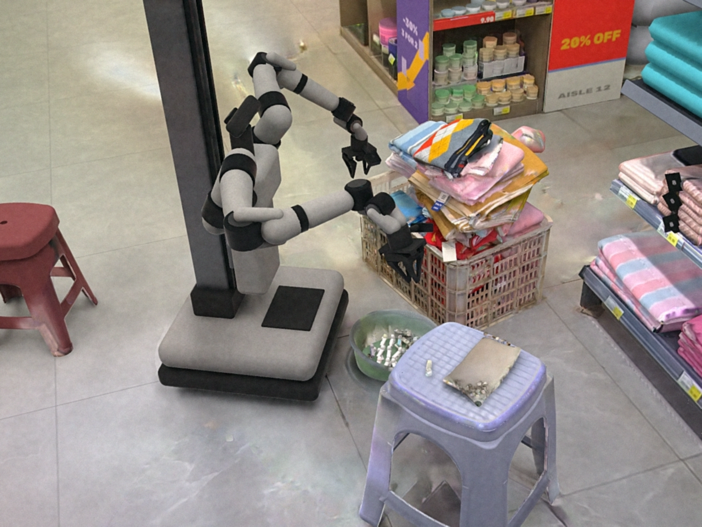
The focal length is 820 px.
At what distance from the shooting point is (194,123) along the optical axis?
2.109 m

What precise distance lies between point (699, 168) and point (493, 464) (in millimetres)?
1057

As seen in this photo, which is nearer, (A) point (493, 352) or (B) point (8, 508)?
(A) point (493, 352)

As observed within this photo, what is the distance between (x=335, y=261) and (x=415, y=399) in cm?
129.8

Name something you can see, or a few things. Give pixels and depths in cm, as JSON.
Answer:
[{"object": "argyle folded textile", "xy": [457, 141], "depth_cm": 235.3}, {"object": "beige tapered slab", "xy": [490, 367], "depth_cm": 179.6}, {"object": "plastic basket", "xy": [453, 287], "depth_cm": 250.8}, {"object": "grey plastic stool", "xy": [490, 452], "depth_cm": 168.8}, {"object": "dark red plastic stool", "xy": [20, 235], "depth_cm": 247.9}]

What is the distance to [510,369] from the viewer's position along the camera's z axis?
1798mm

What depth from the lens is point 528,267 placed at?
266.4 cm

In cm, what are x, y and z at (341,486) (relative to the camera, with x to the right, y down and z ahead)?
(-2.5, 58.8, 215.7)

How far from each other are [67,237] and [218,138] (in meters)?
1.286

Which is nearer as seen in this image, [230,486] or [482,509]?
[482,509]

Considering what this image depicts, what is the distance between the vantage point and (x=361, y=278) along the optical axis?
290.8 cm

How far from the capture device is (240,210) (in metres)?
1.810

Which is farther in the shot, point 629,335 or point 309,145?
point 309,145

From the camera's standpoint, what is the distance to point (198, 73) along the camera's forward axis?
6.675 ft

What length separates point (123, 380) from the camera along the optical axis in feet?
8.307

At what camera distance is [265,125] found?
2256 millimetres

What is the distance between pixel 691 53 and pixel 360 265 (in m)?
1.364

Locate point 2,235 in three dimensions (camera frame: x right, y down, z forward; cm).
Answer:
(-106.1, -8.6, 248.3)
